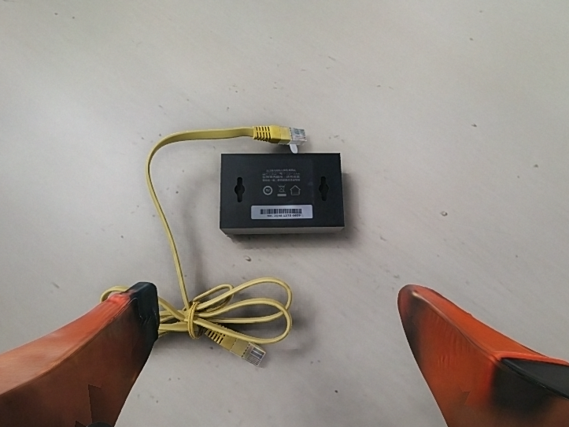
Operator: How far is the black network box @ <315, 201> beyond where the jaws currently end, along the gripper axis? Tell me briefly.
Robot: 95 millimetres or so.
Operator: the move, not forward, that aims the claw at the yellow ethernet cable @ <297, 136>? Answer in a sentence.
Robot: Correction is 11 millimetres to the right and 50 millimetres up.
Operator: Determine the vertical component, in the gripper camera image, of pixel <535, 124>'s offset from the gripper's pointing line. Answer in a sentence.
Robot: Move 57 millimetres up.
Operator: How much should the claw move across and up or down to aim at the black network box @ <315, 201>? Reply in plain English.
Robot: 21 millimetres to the right and 12 millimetres up to line up with the black network box @ <315, 201>.
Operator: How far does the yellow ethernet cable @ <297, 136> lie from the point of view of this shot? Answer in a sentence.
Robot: It's 231 millimetres away.
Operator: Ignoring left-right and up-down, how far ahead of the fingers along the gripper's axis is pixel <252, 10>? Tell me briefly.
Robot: 208 millimetres or so.
